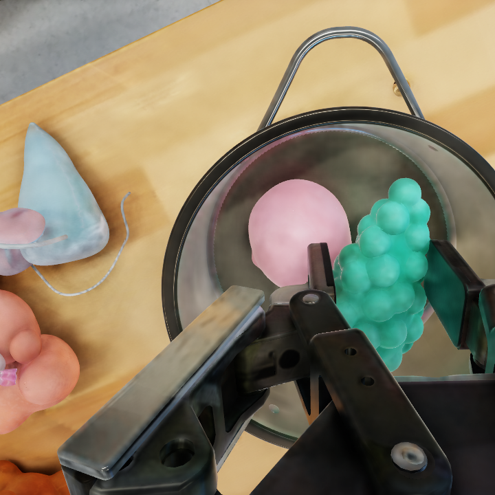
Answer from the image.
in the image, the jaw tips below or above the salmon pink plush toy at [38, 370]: above
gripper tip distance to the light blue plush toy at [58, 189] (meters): 0.129
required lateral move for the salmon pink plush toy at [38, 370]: left
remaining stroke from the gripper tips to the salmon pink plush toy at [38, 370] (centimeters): 0.7
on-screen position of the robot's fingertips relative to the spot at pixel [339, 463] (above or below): above
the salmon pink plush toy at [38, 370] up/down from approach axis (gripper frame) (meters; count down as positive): 0.052
